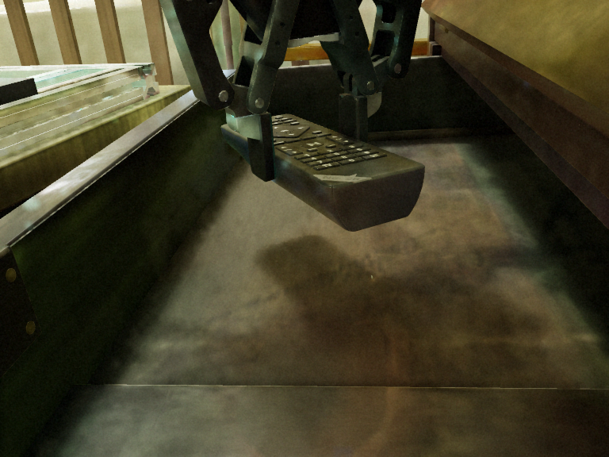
quick q: the remote control @ (343, 190) under 10cm from the cam?
(A) Yes
(B) No
B
distance camera the long thin rod @ (224, 10)
(A) 102.2cm
(B) 52.3cm
A
What's the camera's distance to the surface at (191, 63)?
(A) 52.8cm
(B) 11.8cm
(C) 24.9cm
C
Estimate how far the surface at (24, 198) lies from the long thin rod @ (224, 10) in the physical scene.
(A) 32.4cm
(B) 105.8cm
(C) 48.1cm
(D) 71.3cm
D
Tell me the distance from the viewpoint to the surface at (24, 198).
(A) 20.3cm
(B) 43.5cm
B
Say the depth of the surface at (424, 216).
(A) 159.5cm
(B) 20.1cm
(C) 79.9cm
(D) 40.0cm
D
What depth would a depth sensor at the camera report for the surface at (331, 297)?
(A) 15.6cm
(B) 31.0cm
B
